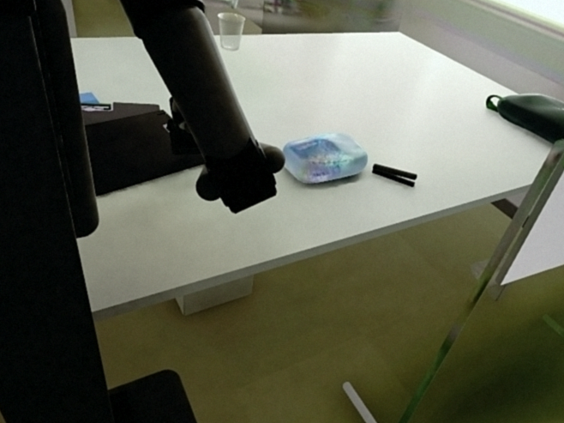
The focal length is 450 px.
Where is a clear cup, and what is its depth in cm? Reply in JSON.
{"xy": [234, 21], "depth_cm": 153.8}
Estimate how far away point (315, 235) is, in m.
0.892
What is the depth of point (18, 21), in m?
0.275
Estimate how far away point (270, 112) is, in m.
1.281
